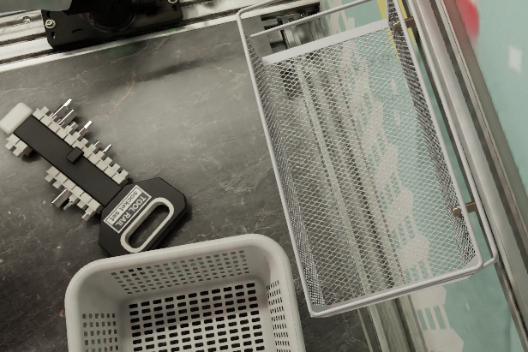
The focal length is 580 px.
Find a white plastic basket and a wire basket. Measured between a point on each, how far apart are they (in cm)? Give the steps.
White plastic basket: at (260, 259), depth ≈ 74.2 cm
Wire basket: at (273, 135), depth ≈ 46.7 cm
Offset across the image ≈ 13.3 cm
Depth offset = 74.2 - 46.7 = 27.5 cm
Total distance = √(offset across the image² + depth offset²) = √(13.3² + 27.5²) = 30.5 cm
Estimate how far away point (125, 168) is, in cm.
82.9
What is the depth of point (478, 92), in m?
0.43
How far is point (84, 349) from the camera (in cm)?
67.4
